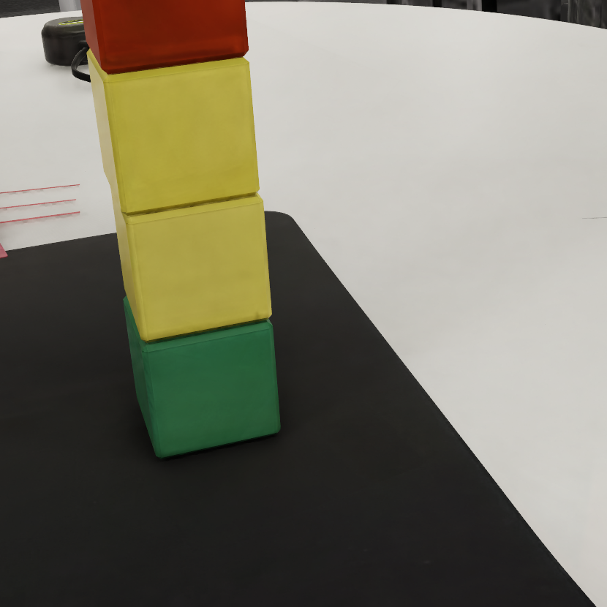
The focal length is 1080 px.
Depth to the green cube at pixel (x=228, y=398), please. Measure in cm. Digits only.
41.1
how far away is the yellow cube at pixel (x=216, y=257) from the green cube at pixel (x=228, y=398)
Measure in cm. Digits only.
5.8
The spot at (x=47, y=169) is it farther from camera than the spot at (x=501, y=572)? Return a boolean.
true
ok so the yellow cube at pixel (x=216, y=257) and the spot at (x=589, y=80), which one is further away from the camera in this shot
spot at (x=589, y=80)
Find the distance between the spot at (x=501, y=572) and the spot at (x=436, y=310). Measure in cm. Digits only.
18.9
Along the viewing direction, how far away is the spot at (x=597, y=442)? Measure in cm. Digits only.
41.4
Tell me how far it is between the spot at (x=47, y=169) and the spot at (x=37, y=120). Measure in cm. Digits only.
12.8
